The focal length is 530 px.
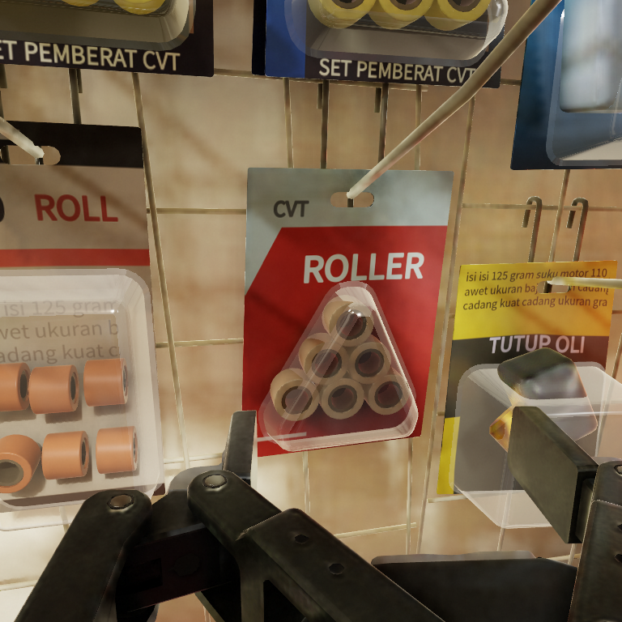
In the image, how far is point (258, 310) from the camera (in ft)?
0.651

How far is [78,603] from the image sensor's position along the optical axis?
0.262 ft

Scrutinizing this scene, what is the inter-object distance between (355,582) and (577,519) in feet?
0.251

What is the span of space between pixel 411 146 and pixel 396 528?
0.598 ft

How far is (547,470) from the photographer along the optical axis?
140mm

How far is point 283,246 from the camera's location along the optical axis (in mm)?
193

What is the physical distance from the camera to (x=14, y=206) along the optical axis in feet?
0.534

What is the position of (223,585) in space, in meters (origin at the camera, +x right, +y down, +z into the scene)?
(-0.019, 0.059, 0.113)

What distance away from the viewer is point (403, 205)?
20.0 centimetres

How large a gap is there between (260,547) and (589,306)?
19.9cm

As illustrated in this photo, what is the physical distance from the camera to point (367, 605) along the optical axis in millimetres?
74

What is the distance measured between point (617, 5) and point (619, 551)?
0.152 m

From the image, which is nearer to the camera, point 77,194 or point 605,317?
point 77,194

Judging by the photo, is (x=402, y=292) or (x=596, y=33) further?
(x=402, y=292)

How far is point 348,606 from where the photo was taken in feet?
0.244

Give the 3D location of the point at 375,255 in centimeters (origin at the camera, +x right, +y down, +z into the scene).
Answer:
(2.5, -2.1, 20.3)

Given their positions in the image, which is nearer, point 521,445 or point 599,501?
point 599,501
